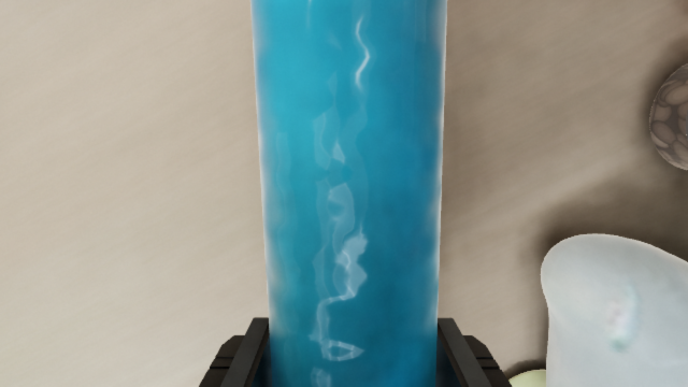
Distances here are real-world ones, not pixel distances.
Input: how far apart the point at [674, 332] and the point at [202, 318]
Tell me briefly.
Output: Approximately 19.2 centimetres.
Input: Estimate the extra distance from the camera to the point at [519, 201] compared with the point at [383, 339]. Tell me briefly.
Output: 9.5 centimetres more distance.
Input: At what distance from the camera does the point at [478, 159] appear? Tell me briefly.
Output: Looks like 17.3 centimetres.
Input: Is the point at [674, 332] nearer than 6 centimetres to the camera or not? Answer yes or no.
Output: No
